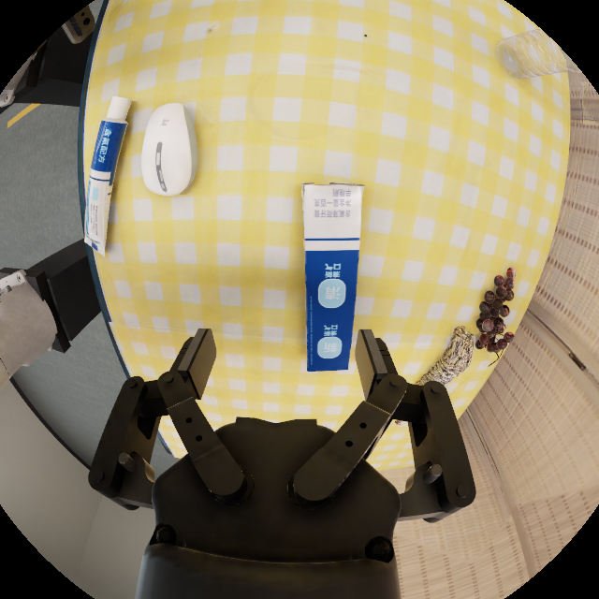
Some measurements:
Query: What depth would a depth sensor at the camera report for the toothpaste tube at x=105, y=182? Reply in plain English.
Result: Approximately 20.1 cm.
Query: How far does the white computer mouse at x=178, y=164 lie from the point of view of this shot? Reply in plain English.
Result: Depth: 20.0 cm.
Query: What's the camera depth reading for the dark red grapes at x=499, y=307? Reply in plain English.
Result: The dark red grapes at x=499, y=307 sits about 27.8 cm away.
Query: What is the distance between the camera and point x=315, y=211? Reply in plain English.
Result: Close to 21.3 cm.
